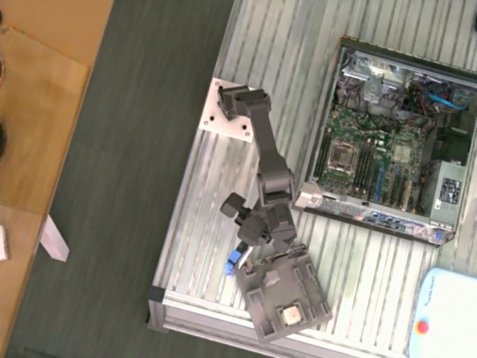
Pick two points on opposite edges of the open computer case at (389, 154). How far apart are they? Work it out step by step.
True span ≈ 49.0 cm
Edge pixels: (371, 229), (415, 55)
Apparent span = √((415 − 371)² + (229 − 55)²) = 179 px
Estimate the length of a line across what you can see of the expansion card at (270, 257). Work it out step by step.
True span ≈ 16.2 cm
Edge pixels: (246, 266), (304, 246)
Apparent span = √((304 − 246)² + (266 − 246)²) = 61 px
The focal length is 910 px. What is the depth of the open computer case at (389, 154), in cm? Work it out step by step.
Depth = focal length × true span / apparent span = 910 × 49.0 / 179 = 249.1 cm
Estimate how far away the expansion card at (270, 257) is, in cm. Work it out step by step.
Depth = focal length × true span / apparent span = 910 × 16.2 / 61 = 241.7 cm
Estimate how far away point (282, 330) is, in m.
2.424
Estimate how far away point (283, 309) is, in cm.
243.9
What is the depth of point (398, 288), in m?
2.484
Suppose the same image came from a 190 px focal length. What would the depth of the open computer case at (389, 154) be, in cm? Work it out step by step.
Depth = focal length × true span / apparent span = 190 × 49.0 / 179 = 52.0 cm
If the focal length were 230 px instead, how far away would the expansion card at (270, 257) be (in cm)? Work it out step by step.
Depth = focal length × true span / apparent span = 230 × 16.2 / 61 = 61.1 cm
